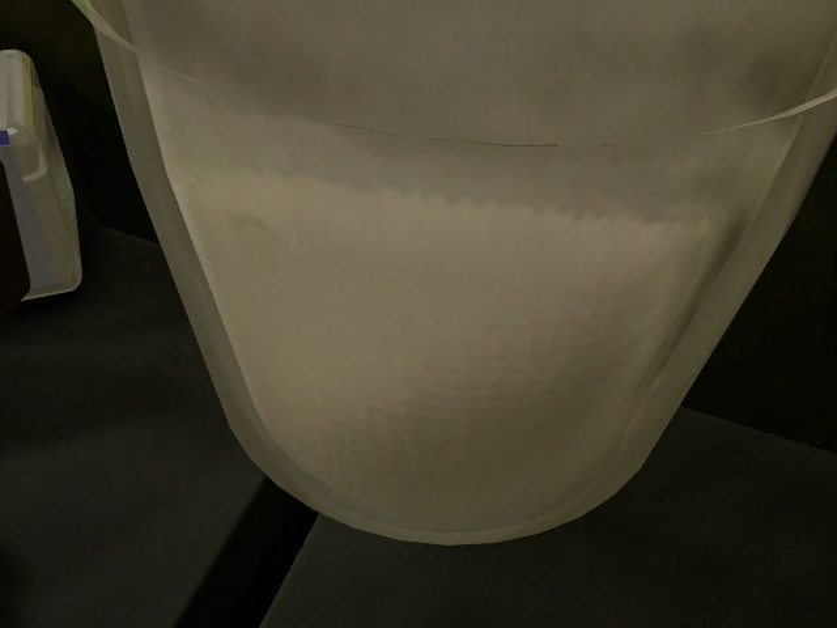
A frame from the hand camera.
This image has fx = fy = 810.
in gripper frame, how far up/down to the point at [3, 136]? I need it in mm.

28 down

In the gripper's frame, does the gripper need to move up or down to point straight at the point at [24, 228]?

down

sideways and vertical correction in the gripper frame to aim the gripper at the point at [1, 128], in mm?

105 left, 26 down

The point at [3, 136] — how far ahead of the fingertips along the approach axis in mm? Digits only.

118

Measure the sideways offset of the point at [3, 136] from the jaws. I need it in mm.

105 left

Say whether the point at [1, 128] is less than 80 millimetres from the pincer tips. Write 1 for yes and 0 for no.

0

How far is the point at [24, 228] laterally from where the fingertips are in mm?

108 left

